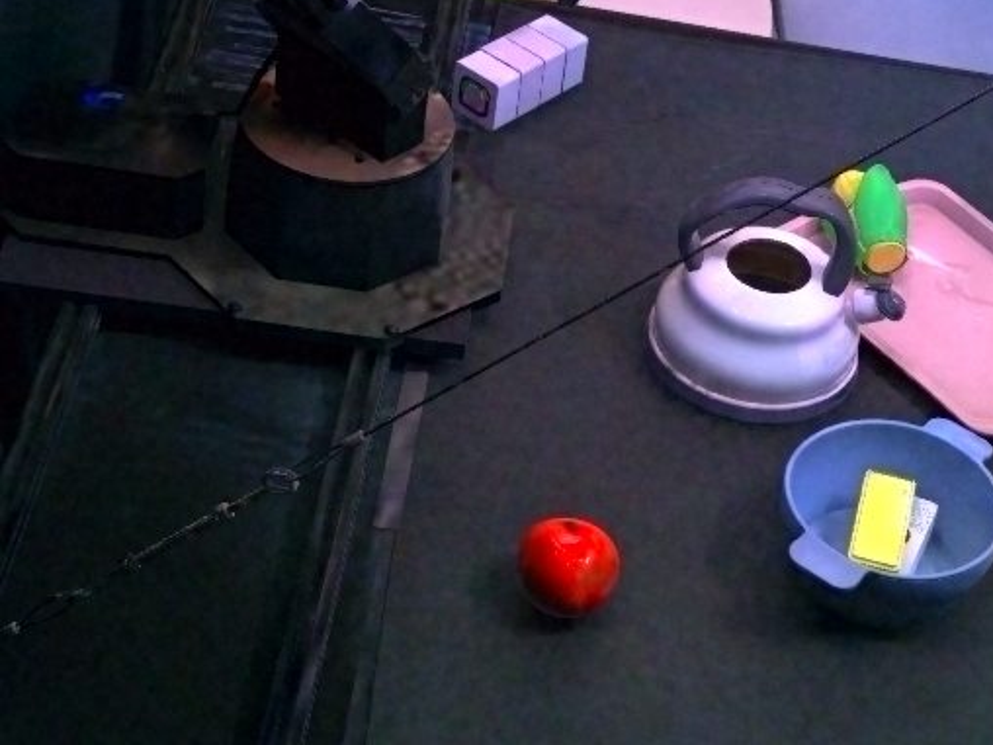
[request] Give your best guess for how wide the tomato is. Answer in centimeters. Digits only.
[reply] 5
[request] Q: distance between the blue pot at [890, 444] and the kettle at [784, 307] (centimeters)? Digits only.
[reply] 10
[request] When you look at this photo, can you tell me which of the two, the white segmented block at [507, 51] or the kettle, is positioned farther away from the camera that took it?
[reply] white segmented block
